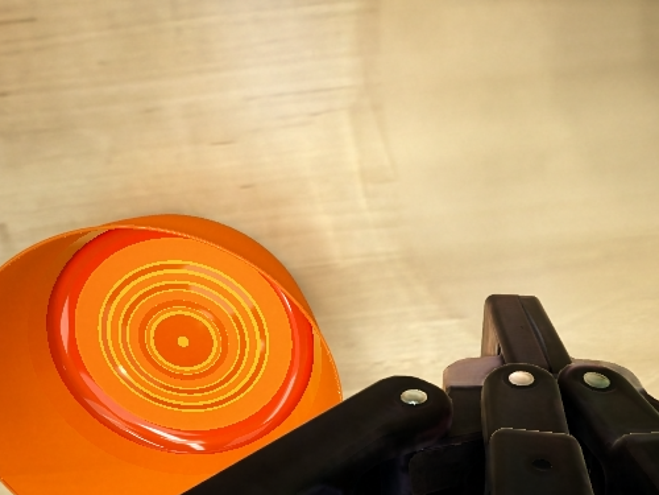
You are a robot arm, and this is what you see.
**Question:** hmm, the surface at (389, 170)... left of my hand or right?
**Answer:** left

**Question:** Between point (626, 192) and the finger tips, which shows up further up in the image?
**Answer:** point (626, 192)

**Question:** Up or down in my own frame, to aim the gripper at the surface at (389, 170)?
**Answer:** up

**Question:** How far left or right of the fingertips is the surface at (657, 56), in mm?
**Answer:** right by 58 millimeters

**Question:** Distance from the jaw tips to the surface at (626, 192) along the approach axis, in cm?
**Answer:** 9.2 centimeters

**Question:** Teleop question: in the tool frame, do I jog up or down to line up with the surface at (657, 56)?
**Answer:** up

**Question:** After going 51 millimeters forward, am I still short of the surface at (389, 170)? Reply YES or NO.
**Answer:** YES

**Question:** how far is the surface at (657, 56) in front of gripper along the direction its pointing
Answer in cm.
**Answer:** 9.1 centimeters

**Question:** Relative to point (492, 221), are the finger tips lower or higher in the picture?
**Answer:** lower

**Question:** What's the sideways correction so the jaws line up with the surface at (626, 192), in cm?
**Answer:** right by 5.5 centimeters

